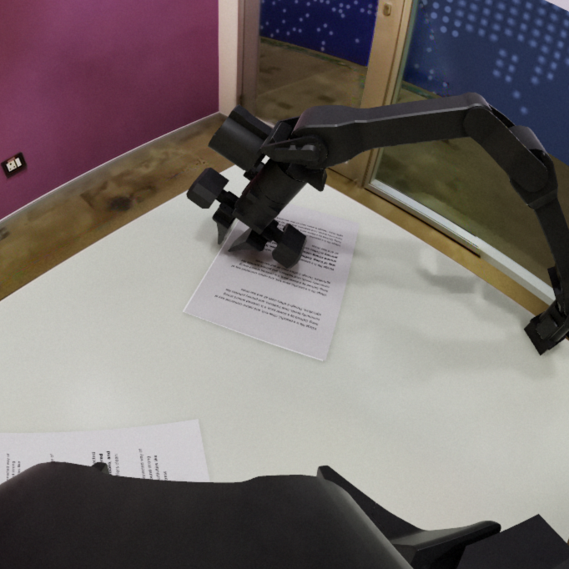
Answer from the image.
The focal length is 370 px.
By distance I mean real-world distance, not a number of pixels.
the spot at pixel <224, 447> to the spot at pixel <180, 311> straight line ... 20.7 centimetres
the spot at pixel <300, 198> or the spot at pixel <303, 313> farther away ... The spot at pixel <300, 198>
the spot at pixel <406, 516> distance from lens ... 37.0 centimetres
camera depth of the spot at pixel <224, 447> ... 40.3 centimetres
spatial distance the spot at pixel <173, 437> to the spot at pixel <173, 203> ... 43.5 centimetres
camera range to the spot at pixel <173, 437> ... 39.9 centimetres
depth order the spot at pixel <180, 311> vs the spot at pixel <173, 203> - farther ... The spot at pixel <173, 203>
